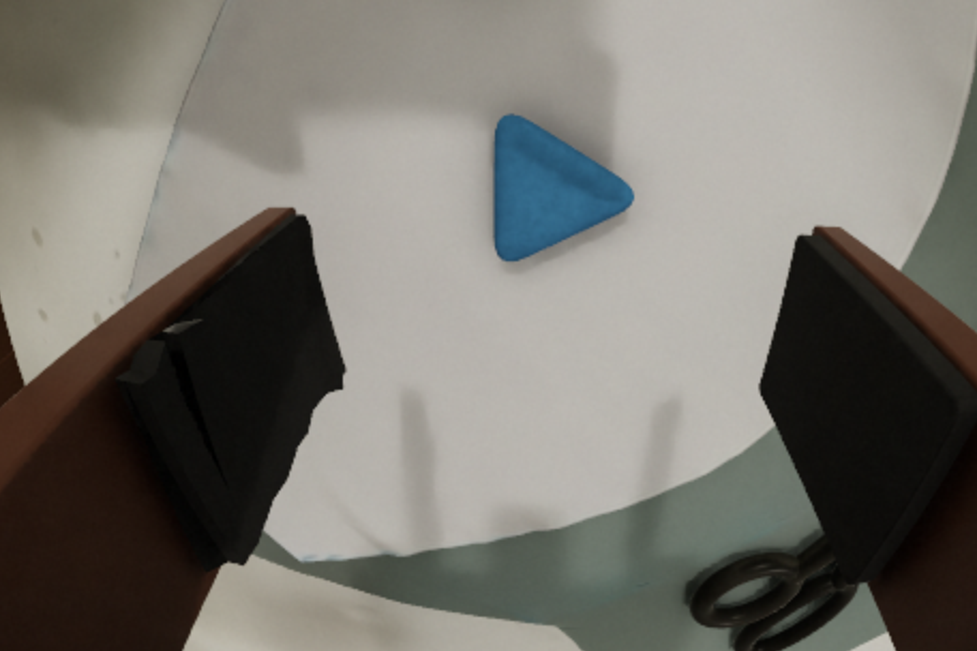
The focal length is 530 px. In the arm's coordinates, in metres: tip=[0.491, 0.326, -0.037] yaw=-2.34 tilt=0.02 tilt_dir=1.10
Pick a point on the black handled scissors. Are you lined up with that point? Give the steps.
Black handled scissors: at (759, 619)
Going straight down, the gripper lands at: (559, 197)
Offset right in the image ≈ 0.101 m
Offset up in the image ≈ -0.196 m
Image right, in the arm's axes = (cos(yaw), sin(yaw)) = (cos(-2.34), sin(-2.34)) = (-0.696, -0.718)
Image up, in the arm's axes = (-sin(yaw), cos(yaw)) = (0.718, -0.696)
Move = offset right × image right + offset up × image up = 0.101 × (-0.696, -0.718) + (-0.196) × (0.718, -0.696) = (-0.211, 0.064) m
Goal = tip + move = (0.491, 0.326) + (-0.211, 0.064) = (0.280, 0.390) m
Length of the move = √((-0.211)² + 0.064²) = 0.220 m
Lined up (within 0.02 m)? 0.220 ≥ 0.02, so no
